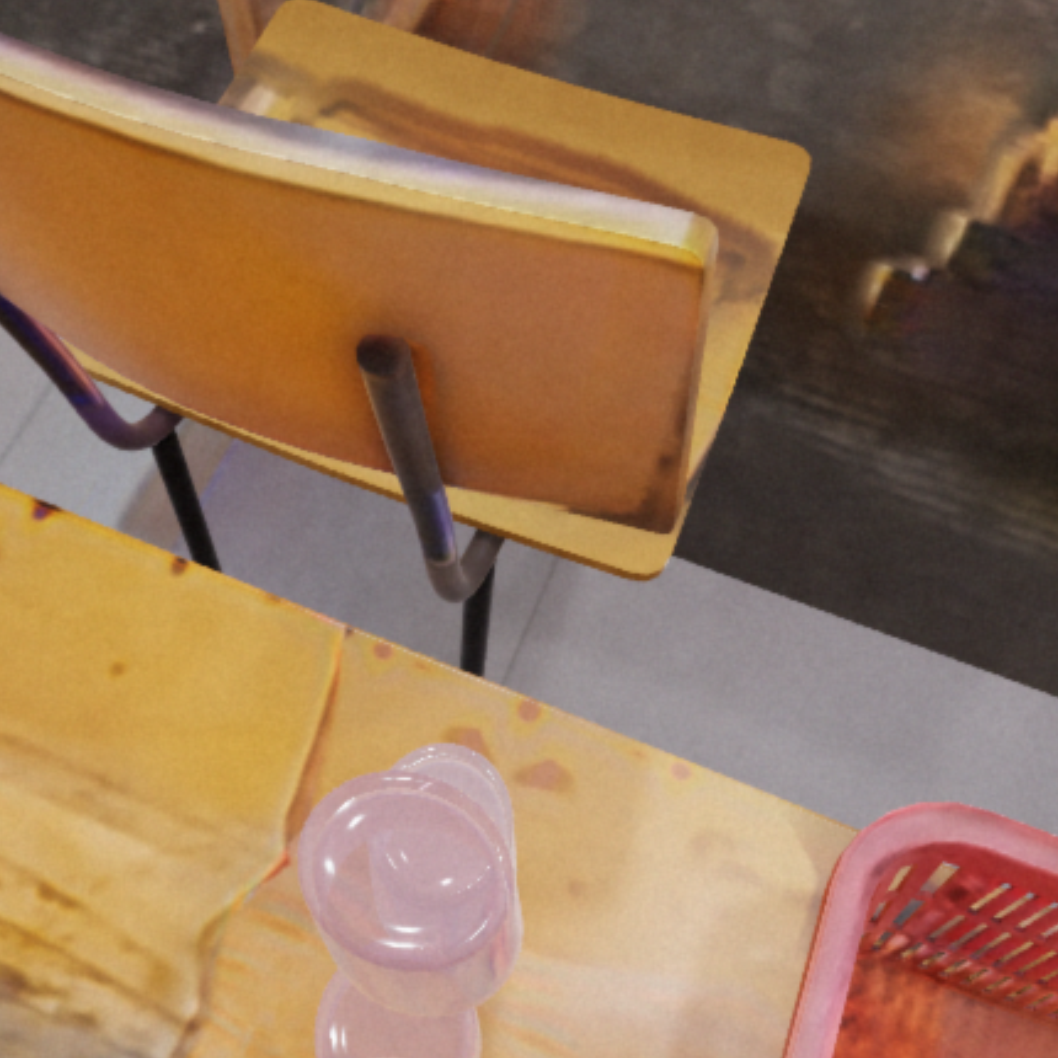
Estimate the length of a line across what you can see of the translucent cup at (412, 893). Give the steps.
True size ≈ 4.8 cm
Edges: (317, 925), (511, 860)
Size in pixels = √((511 - 317)² + (925 - 860)²) = 205 px
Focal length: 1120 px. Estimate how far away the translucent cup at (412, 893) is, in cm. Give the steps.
Depth = focal length · true size / size in pixels = 1120 · 4.8 / 205 = 26.2 cm
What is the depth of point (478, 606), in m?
0.744
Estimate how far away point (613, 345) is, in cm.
37.4
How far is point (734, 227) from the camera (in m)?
0.757
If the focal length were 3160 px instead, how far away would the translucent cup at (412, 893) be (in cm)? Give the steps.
Depth = focal length · true size / size in pixels = 3160 · 4.8 / 205 = 74.0 cm
